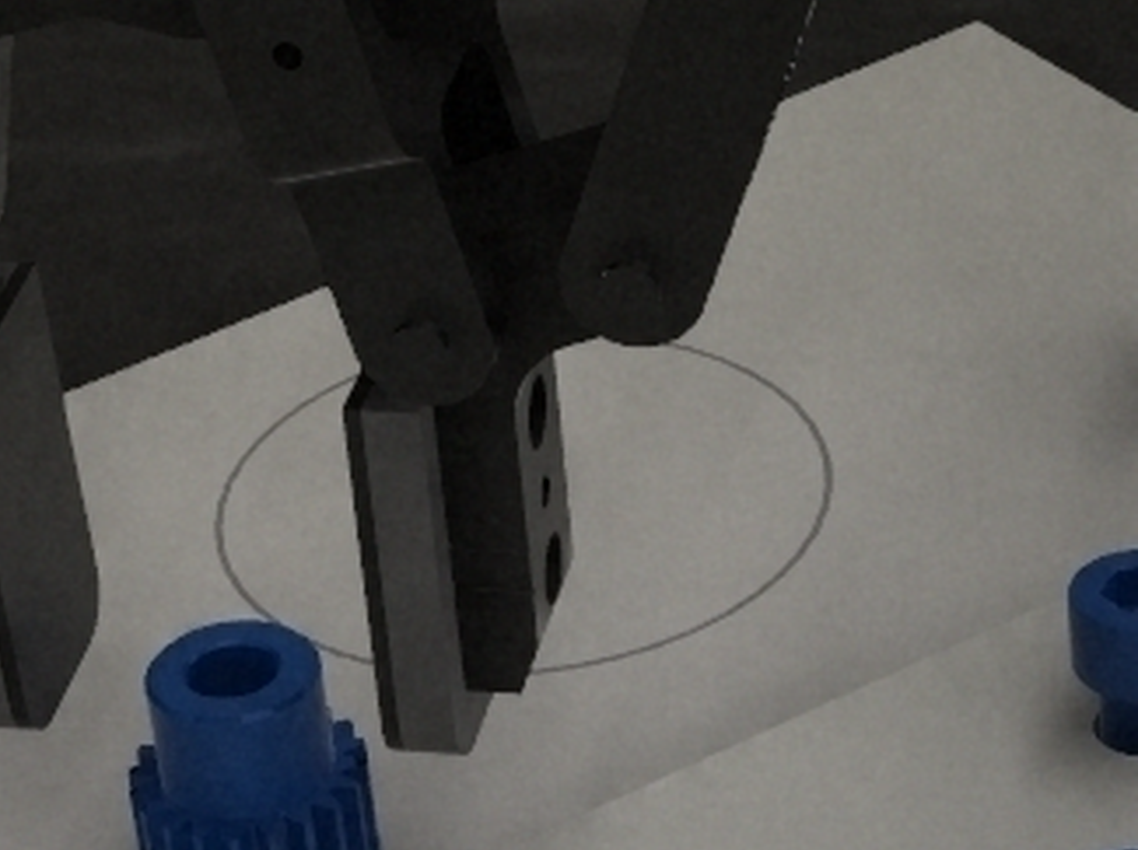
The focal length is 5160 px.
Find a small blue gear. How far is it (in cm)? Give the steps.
Location: (281, 837)
Edge pixels: (130, 794), (367, 761)
Size in the image = √((367 - 130)² + (794 - 761)²) = 239 px
Real size ≈ 2.2 cm
Distance from the camera = focal length · real size / size in the image = 5160 · 2.2 / 239 = 47.5 cm
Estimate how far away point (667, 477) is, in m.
0.52
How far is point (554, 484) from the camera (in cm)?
44.2
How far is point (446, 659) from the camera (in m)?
0.44
